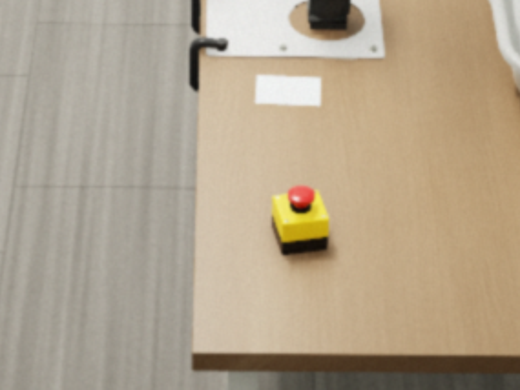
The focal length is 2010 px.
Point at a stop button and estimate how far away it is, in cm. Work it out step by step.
Pixel: (311, 232)
Opposite edges: (300, 185), (300, 253)
Size in the image = 253 - 185 = 68 px
Actual size ~ 9.7 cm
Distance = focal length * actual size / size in the image = 2010 * 9.7 / 68 = 286.7 cm
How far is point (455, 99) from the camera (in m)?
3.172
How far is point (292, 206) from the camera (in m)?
2.845
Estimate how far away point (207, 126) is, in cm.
309.7
